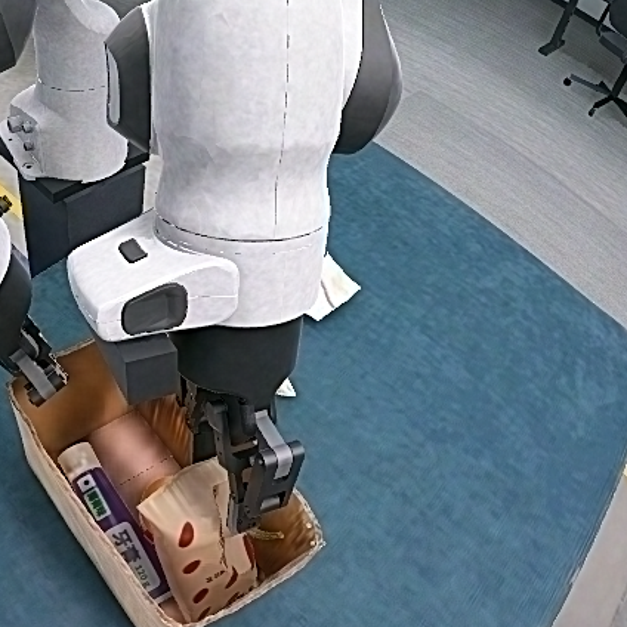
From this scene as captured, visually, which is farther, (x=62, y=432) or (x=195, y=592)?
(x=62, y=432)

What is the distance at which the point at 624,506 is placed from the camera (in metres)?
1.655

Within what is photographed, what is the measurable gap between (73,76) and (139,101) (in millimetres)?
478

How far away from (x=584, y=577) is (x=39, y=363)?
1.582 meters

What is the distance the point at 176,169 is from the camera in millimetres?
262

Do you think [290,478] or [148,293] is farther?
[290,478]

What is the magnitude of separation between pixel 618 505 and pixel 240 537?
5.234ft

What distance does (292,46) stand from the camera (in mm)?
227

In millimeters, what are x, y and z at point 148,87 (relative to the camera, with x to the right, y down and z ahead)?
(-75, -111, 274)

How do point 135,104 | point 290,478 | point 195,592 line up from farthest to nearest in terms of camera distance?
1. point 195,592
2. point 290,478
3. point 135,104

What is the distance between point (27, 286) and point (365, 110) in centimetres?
22.8

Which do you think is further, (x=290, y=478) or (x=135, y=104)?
(x=290, y=478)

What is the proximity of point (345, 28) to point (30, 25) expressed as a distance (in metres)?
0.178

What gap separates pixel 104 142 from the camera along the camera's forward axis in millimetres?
764

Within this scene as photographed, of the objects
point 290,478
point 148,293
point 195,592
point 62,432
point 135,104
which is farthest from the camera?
point 62,432

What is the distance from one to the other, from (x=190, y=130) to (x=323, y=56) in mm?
64

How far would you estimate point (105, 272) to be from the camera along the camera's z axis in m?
0.269

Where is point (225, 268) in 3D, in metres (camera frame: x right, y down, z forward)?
(-0.039, -0.020, 0.268)

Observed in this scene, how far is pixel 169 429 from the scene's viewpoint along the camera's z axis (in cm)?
54.6

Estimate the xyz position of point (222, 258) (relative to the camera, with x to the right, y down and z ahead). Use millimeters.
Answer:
(-40, -25, 269)

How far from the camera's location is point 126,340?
0.269m

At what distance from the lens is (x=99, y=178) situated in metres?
0.789

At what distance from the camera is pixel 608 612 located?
1412mm
